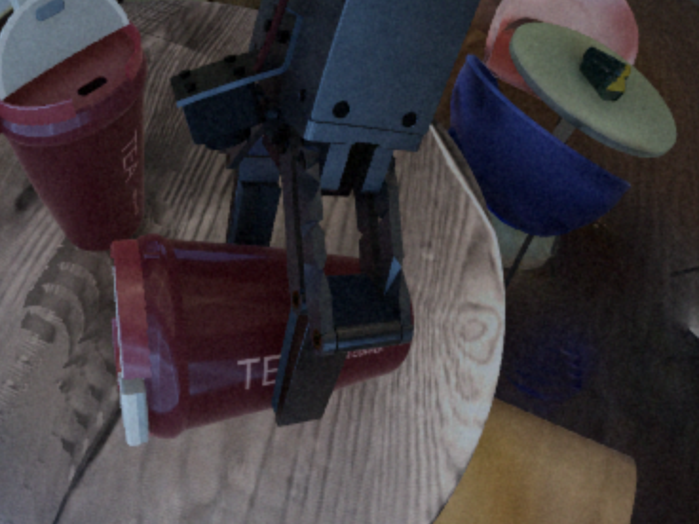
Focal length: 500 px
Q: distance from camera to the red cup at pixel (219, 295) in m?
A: 0.187 m
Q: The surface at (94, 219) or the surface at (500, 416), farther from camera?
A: the surface at (500, 416)
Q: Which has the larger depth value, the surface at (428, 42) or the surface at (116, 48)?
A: the surface at (116, 48)
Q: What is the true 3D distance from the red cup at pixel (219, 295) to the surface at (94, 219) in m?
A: 0.141 m
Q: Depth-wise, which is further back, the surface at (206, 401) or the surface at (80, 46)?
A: the surface at (80, 46)
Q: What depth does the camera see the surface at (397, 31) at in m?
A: 0.128 m
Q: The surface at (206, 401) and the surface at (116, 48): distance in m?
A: 0.185 m
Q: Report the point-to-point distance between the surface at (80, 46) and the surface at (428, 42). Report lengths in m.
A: 0.185 m
